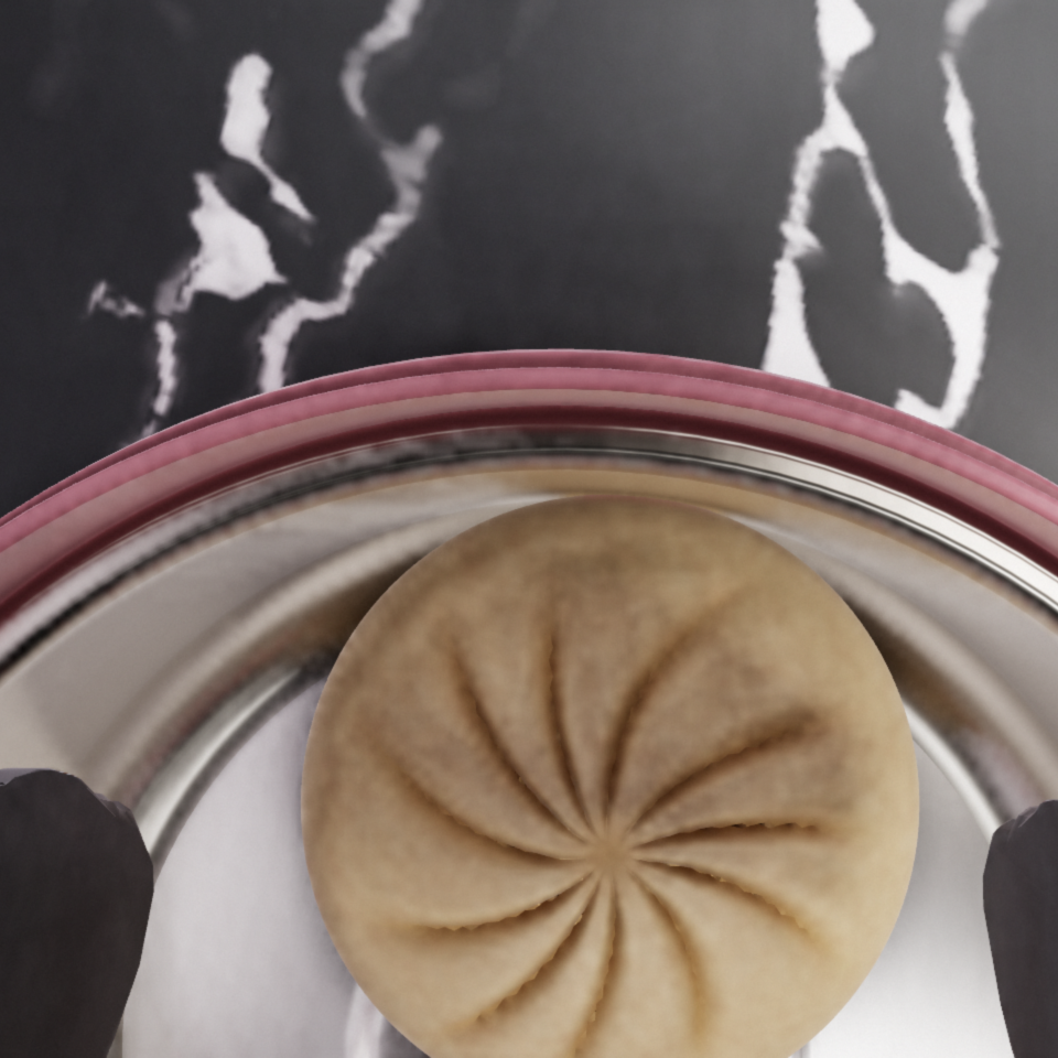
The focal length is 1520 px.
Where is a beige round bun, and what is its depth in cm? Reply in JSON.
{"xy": [547, 769], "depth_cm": 12.9}
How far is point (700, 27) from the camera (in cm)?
16.9
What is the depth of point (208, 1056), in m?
0.17
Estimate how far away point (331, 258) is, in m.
0.17
